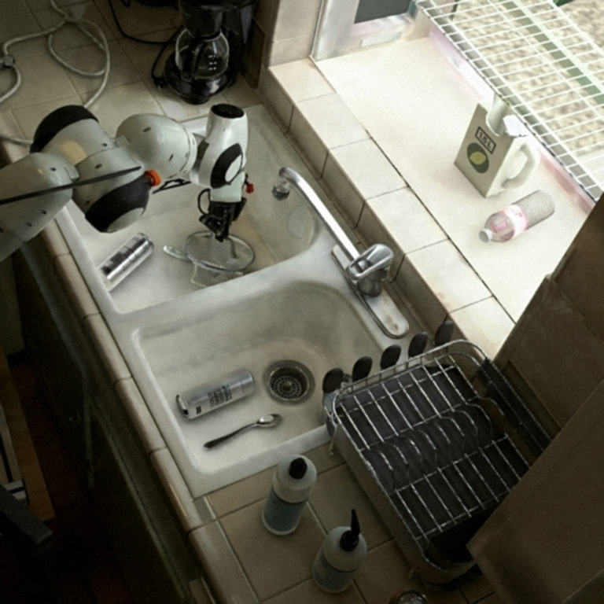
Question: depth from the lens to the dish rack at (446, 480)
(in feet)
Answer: 5.0

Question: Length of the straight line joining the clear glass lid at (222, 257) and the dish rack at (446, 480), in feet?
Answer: 2.6

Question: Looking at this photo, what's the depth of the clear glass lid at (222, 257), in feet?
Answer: 6.7

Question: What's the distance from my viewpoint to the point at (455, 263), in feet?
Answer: 5.8

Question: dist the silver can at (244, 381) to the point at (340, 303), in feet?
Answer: 0.8

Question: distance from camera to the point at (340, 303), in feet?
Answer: 5.9

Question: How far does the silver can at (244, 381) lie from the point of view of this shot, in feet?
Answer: 5.9

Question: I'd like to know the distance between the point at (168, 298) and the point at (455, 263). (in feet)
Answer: 2.2

